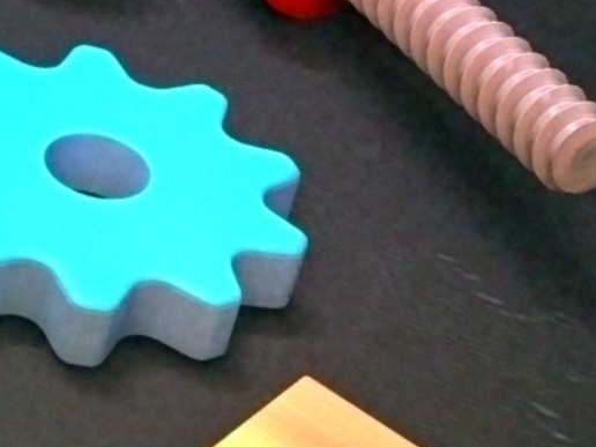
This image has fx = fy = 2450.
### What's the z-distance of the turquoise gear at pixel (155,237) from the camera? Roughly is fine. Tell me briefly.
Somewhere near 29 cm.

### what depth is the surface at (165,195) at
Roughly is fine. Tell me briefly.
The depth is 30 cm.

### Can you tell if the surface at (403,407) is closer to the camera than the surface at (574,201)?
yes

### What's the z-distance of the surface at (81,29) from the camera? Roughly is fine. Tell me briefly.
Maybe 34 cm.

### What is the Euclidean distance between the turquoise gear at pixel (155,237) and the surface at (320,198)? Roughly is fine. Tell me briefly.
approx 4 cm

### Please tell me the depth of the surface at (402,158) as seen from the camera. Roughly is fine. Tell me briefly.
Looks like 33 cm.

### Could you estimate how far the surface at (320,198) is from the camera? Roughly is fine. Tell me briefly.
Estimated at 32 cm.

